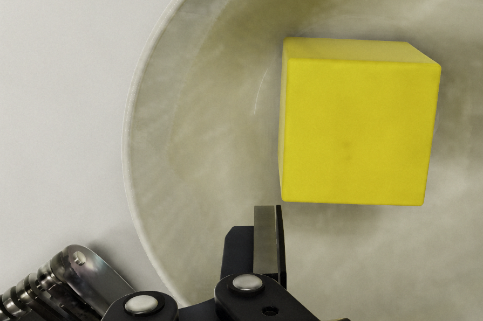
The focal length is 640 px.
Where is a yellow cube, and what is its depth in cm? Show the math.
Pixel: (375, 113)
Endpoints: (279, 118), (434, 125)
Size in pixels = sqrt((434 - 279)**2 + (125 - 118)**2) = 155 px
Actual size ~ 5.2 cm
Distance from the camera = focal length * actual size / size in pixels = 640 * 5.2 / 155 = 21.5 cm
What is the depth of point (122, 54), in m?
0.258
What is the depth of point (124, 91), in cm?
26.3
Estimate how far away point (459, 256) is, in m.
0.242
